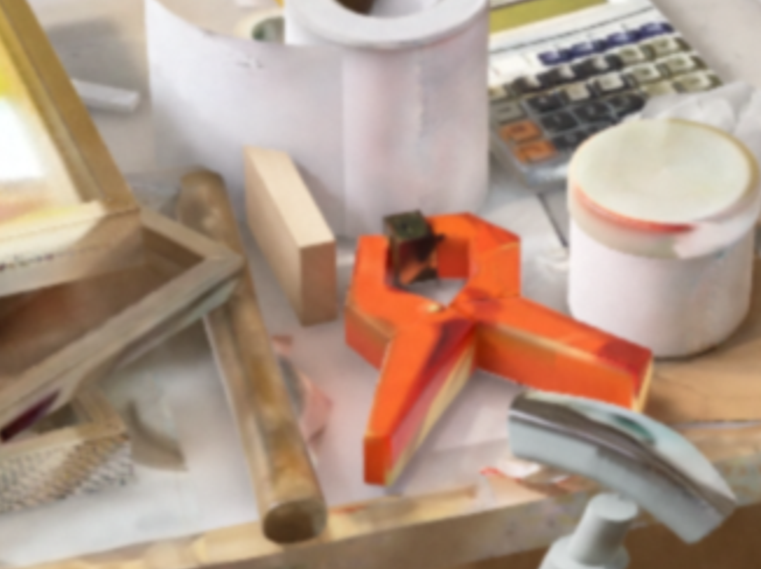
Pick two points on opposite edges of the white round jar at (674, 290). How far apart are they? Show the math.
Actual size ~ 7.0 cm
Opposite edges: (569, 286), (748, 293)
Size in the image = sqrt((748 - 569)**2 + (293 - 286)**2) = 179 px
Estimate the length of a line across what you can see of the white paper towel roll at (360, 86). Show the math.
Actual size ~ 14.1 cm
Opposite edges: (149, 86), (487, 86)
Size in the image = 487 - 149 = 338 px
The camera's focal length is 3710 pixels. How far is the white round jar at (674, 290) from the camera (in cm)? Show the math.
Distance from the camera = focal length * actual size / size in the image = 3710 * 7.0 / 179 = 145.1 cm
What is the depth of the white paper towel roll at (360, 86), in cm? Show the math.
Distance from the camera = focal length * actual size / size in the image = 3710 * 14.1 / 338 = 154.8 cm
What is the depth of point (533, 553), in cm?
236.8
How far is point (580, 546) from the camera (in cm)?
136.7
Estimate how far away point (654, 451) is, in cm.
134.3
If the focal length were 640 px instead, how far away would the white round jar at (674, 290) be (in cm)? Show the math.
Distance from the camera = focal length * actual size / size in the image = 640 * 7.0 / 179 = 25.0 cm
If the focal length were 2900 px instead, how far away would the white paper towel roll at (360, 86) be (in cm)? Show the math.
Distance from the camera = focal length * actual size / size in the image = 2900 * 14.1 / 338 = 121.0 cm
